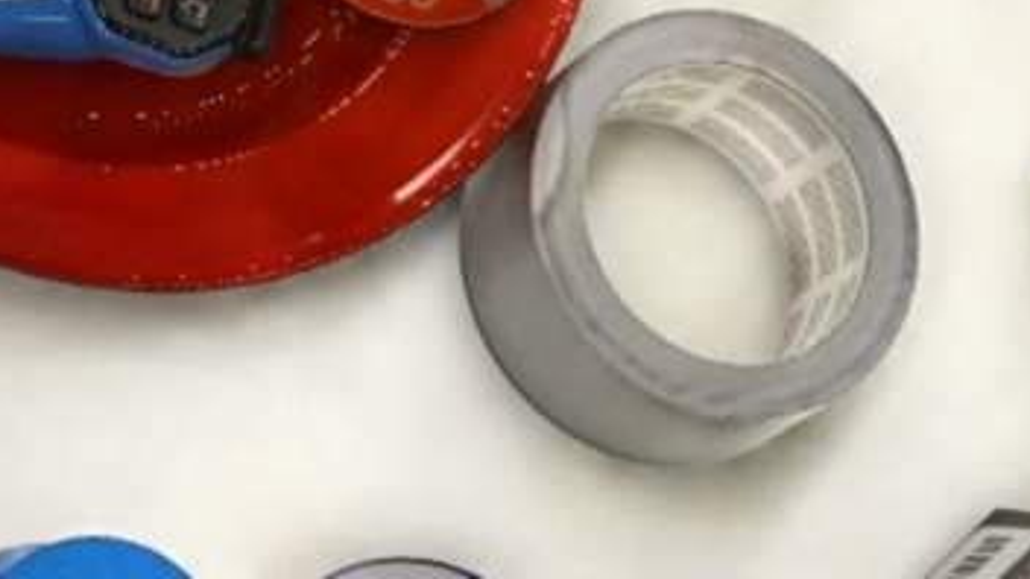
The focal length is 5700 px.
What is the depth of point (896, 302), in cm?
138.8
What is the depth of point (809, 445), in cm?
141.9
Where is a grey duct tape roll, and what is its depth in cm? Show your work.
Location: (534, 308)
Edges: (497, 366), (877, 113)
Apparent size = sqrt((877 - 497)^2 + (366 - 113)^2) = 457 px
True size: about 11.2 cm
Distance from the camera = focal length * true size / apparent size = 5700 * 11.2 / 457 = 139.7 cm
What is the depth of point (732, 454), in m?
1.402
